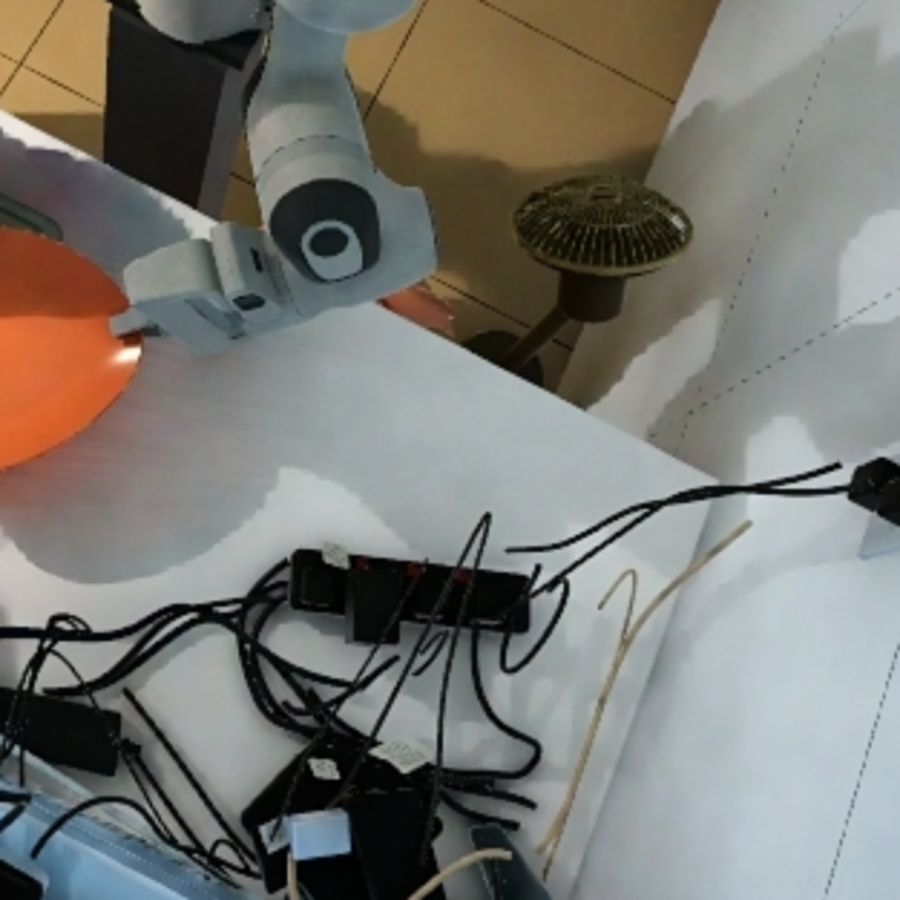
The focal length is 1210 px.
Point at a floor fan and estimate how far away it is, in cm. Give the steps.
Location: (616, 248)
Opposite edges: (509, 212), (610, 318)
Span in pixels = √((610 - 509)² + (318 - 212)²) = 146 px
Physical span ≈ 21.6 cm
Distance = focal length × physical span / span in pixels = 1210 × 21.6 / 146 = 179.0 cm
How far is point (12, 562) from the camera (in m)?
1.122
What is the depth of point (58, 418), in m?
1.071
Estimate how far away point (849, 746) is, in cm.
83.3
